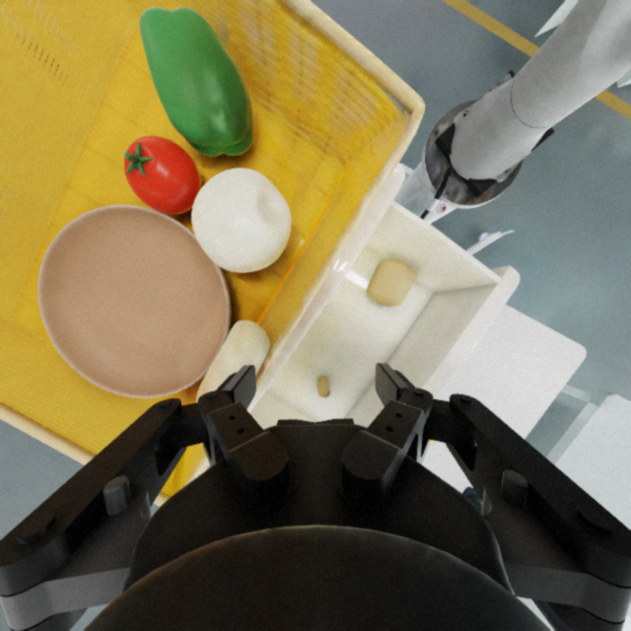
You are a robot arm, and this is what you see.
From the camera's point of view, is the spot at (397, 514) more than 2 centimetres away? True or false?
true
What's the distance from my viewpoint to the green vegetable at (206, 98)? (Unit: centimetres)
approx. 15.6 centimetres
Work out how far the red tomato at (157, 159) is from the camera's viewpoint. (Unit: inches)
approx. 6.5 inches
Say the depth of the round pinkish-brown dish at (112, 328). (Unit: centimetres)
approx. 23.3 centimetres
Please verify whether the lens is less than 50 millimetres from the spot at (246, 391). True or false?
false
